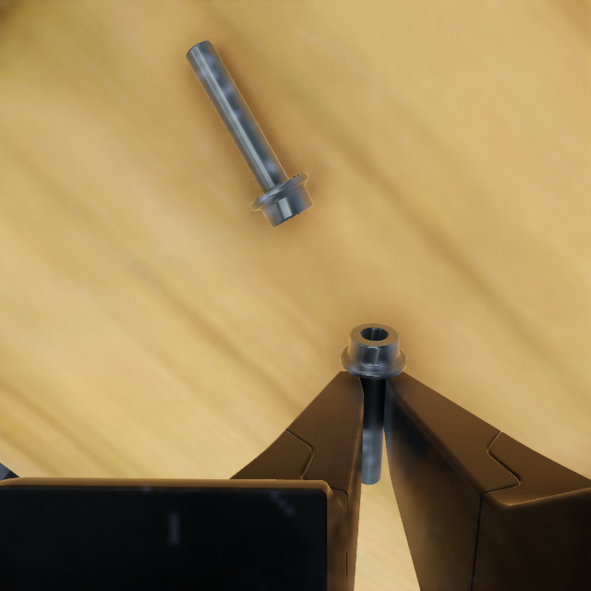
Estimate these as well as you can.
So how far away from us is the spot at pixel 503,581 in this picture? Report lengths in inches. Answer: Approximately 2.1 inches
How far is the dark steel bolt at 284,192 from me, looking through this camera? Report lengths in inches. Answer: Approximately 3.8 inches
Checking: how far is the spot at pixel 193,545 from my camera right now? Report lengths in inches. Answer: Approximately 1.5 inches
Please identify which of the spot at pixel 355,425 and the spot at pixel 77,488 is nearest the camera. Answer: The spot at pixel 77,488
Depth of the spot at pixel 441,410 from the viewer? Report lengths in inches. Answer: Approximately 3.3 inches
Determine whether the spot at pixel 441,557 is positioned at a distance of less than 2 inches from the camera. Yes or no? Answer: No
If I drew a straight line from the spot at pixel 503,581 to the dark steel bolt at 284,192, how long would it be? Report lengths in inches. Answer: Approximately 2.7 inches
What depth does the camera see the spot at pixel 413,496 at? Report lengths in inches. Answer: Approximately 3.3 inches
